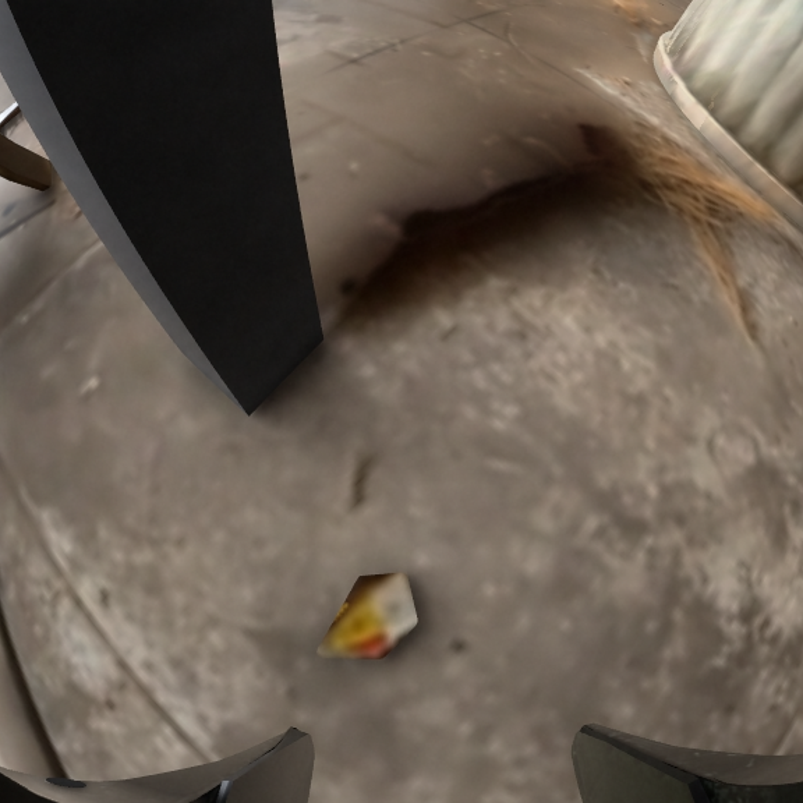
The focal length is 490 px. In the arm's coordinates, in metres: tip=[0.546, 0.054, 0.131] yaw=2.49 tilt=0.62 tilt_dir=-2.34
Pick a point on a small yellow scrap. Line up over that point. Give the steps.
Small yellow scrap: at (381, 605)
Spot straight below the gripper: (423, 688)
Error right in the image ≈ -0.014 m
Error up in the image ≈ 0.030 m
Image right, in the arm's axes = (cos(yaw), sin(yaw)) = (cos(2.49), sin(2.49)) = (-0.795, 0.606)
Image up, in the arm's axes = (-sin(yaw), cos(yaw)) = (-0.606, -0.795)
Move = error right · image right + error up · image up = -0.014 · (-0.795, 0.606) + 0.030 · (-0.606, -0.795) = (-0.007, -0.032) m
New position = tip + move = (0.546, 0.054) + (-0.007, -0.032) = (0.539, 0.022) m
Length of the move = √((-0.007)² + (-0.032)²) = 0.033 m
Already lined up (within 0.02 m)? 0.033 ≥ 0.02, so no
